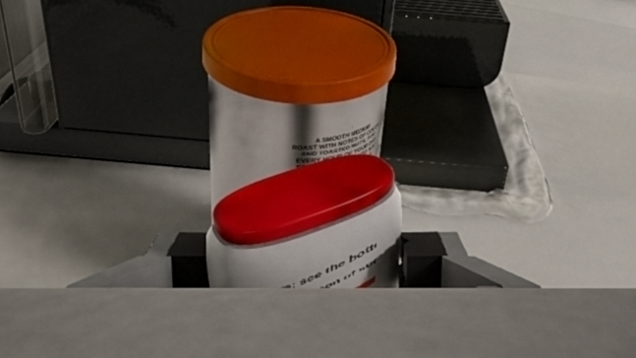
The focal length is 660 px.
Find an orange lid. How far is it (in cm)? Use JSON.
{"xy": [353, 47], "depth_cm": 25.9}
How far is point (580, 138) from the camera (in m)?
0.471
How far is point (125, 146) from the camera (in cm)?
39.7
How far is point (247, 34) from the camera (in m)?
0.264
